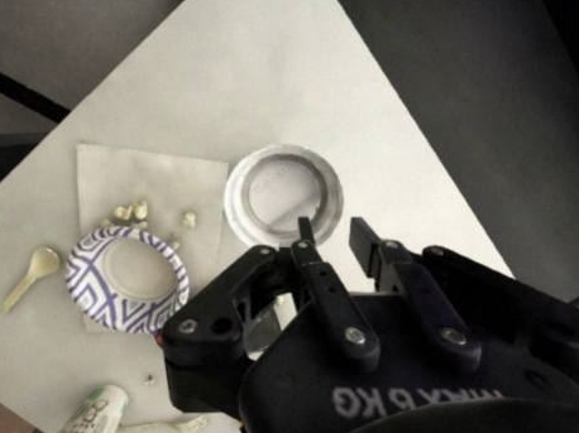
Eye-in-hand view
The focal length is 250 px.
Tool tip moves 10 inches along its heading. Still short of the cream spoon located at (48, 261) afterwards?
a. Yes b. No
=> b. No
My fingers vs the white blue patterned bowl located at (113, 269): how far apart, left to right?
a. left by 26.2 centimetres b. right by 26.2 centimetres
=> a. left by 26.2 centimetres
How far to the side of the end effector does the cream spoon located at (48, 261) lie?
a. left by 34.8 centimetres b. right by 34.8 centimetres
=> a. left by 34.8 centimetres
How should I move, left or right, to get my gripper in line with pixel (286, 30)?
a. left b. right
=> a. left
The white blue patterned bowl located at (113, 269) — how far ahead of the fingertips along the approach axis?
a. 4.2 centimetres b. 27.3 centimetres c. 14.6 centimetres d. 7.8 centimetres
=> c. 14.6 centimetres
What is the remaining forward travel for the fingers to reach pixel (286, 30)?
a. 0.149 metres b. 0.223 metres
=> a. 0.149 metres
